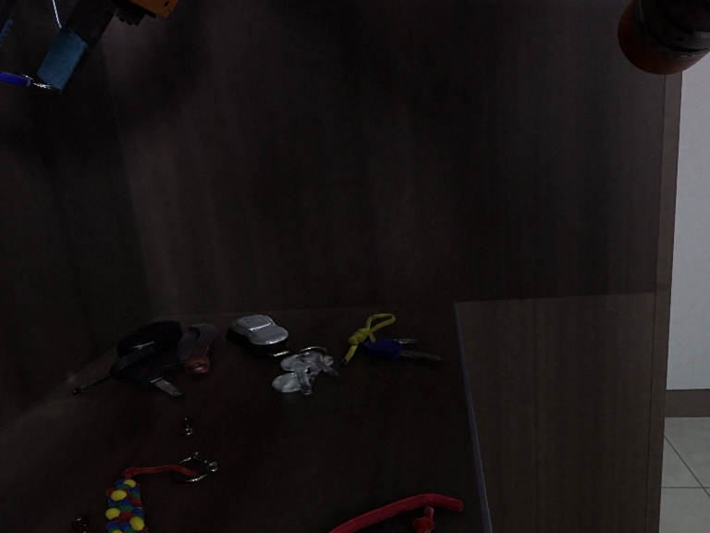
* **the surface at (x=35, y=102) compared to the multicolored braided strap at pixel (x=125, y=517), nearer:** the multicolored braided strap at pixel (x=125, y=517)
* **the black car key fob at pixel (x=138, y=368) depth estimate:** 18 inches
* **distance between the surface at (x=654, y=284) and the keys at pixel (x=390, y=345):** 12 inches
